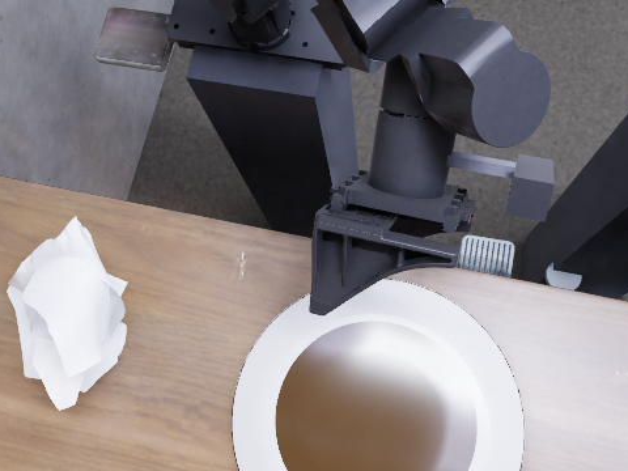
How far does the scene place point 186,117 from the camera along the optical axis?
66.24 inches

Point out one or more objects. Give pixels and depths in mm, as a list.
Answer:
- crumpled white paper [68, 310]: 562 mm

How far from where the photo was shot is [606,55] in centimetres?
162.5

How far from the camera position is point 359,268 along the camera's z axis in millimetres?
506

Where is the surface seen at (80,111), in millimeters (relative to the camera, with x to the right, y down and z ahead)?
(-457, -242, 1360)

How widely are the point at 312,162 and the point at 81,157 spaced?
67.2 cm

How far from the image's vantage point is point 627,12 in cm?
164.7

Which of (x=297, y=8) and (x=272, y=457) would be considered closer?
(x=272, y=457)

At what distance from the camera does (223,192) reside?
1.626 metres

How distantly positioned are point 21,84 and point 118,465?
29.89 inches

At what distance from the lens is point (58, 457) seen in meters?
0.649

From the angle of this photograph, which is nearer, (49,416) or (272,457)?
(272,457)

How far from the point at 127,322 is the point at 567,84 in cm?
127.9

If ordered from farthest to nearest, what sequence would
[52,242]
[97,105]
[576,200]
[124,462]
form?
[97,105] > [576,200] > [124,462] > [52,242]

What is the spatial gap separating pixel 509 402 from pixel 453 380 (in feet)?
0.172

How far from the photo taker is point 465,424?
609mm

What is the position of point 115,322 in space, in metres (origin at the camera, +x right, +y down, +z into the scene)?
(-0.182, 0.080, 0.638)

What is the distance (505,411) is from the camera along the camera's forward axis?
2.018 feet
